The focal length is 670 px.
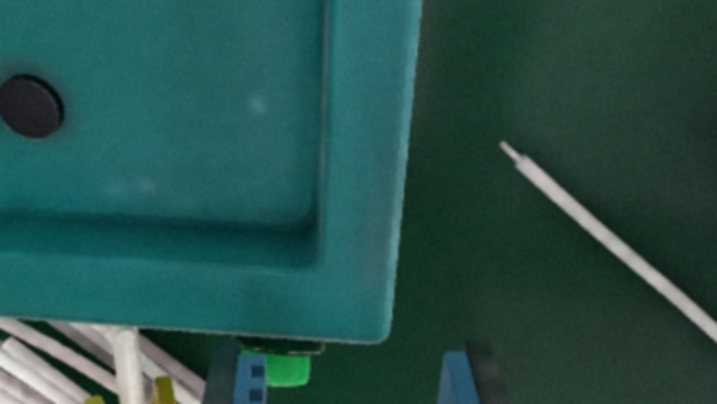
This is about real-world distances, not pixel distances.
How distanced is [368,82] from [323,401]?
0.149 meters

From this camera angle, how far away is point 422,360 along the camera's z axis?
210 millimetres

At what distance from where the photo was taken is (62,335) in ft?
0.709

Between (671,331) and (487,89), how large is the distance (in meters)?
0.089

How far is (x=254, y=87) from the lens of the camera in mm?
110

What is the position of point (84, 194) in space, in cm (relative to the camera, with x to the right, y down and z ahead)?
(-5.1, -0.2, 12.3)

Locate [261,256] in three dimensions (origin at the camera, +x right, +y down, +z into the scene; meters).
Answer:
(-0.017, 0.009, 0.118)

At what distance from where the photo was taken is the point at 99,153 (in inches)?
4.64

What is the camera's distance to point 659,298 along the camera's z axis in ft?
0.633

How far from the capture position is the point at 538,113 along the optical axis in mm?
168

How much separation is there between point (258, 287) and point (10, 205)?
5.1cm

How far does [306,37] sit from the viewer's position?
0.345 feet

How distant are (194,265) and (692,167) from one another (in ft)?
0.412

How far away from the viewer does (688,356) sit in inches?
7.96

